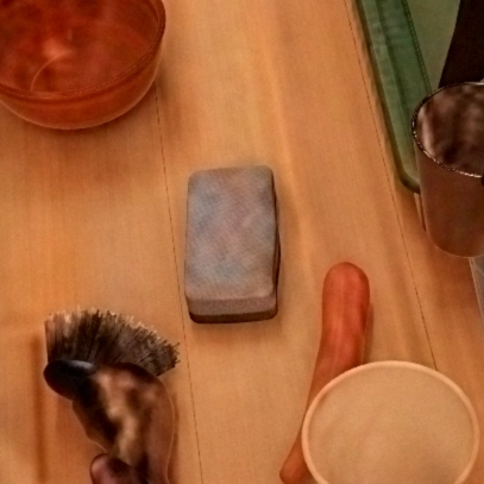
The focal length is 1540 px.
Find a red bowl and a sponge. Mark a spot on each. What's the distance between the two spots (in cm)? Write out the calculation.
Red bowl: at (35, 45), depth ≈ 113.9 cm
Sponge: at (242, 253), depth ≈ 97.7 cm
Difference in the image plane ≈ 22.3 cm
Depth difference = 113.9 − 97.7 = 16.2 cm
Straight-line distance = √(difference in the image plane² + depth difference²) = √(22.3² + 16.2²) = 27.6 cm
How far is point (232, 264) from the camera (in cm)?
97.2
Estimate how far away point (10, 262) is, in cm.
101.7
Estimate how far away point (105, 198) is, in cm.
105.1
